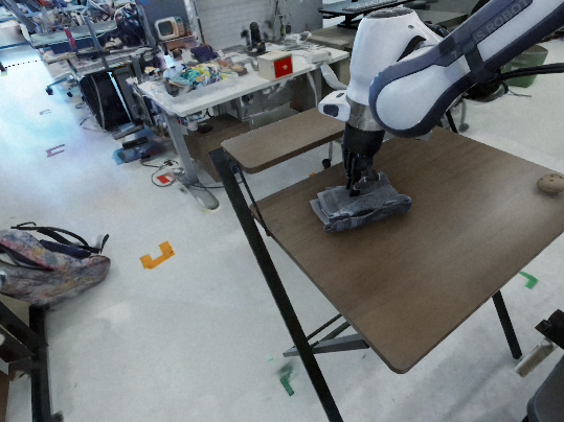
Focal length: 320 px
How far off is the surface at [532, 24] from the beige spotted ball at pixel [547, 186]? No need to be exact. 50 centimeters.
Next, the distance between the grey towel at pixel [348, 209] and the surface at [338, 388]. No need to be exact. 75 centimeters.
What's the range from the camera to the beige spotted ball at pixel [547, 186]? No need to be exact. 65 centimeters.
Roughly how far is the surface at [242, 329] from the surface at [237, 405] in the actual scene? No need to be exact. 26 centimeters.
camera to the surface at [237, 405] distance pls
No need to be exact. 108 centimeters.
